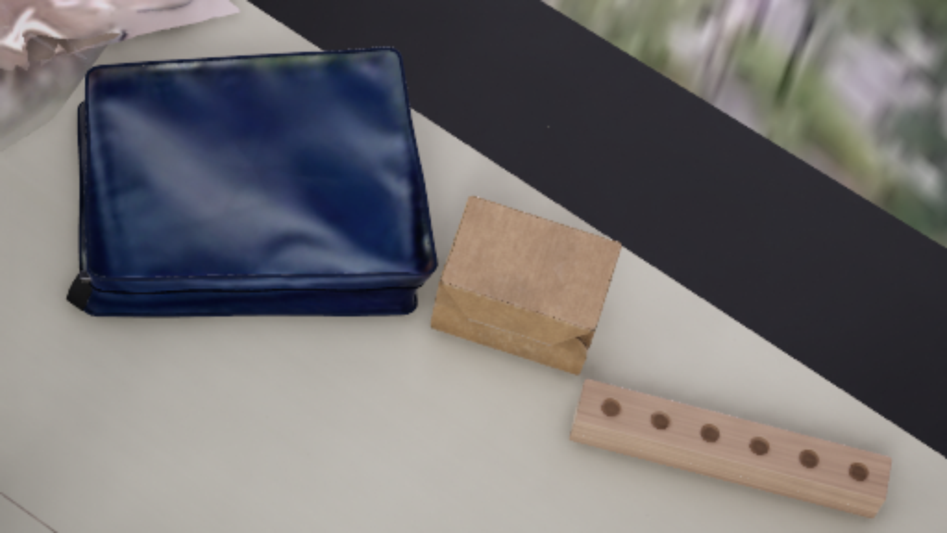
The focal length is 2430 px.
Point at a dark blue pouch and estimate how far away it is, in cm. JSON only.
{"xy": [296, 202], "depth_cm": 154.9}
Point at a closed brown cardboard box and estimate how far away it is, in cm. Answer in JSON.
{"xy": [520, 304], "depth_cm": 151.5}
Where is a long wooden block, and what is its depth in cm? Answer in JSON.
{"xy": [690, 446], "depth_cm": 152.5}
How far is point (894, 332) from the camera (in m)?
2.030
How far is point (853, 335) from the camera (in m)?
2.024
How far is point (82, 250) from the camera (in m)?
1.570
